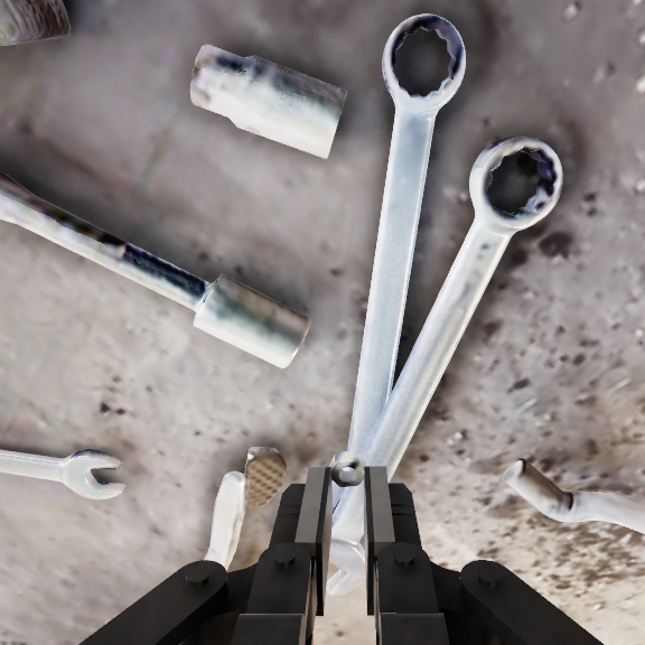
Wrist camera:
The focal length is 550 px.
Operator: Which way is the pedal at column 228, row 502 from the gripper, left or right?
Robot: left
Operator: whats the distance to the socket at column 288, row 113 from the gripper fingers
(Unit: cm) Digits only.
Robot: 11.5
Operator: Tell me how to nudge the arm so it's aiming right at the large silver wrench at column 385, row 332. (Unit: cm) Digits only. Count right and up as positive.
Robot: +1.4, +3.7
Operator: What forward advance puts the fingertips level with the pedal at column 228, row 502? (Unit: cm) Digits only.
Robot: 6.9
Operator: How far forward must the end effector still travel before its fingertips draw level with the large silver wrench at column 385, row 332? (Unit: cm) Digits only.
Robot: 5.4
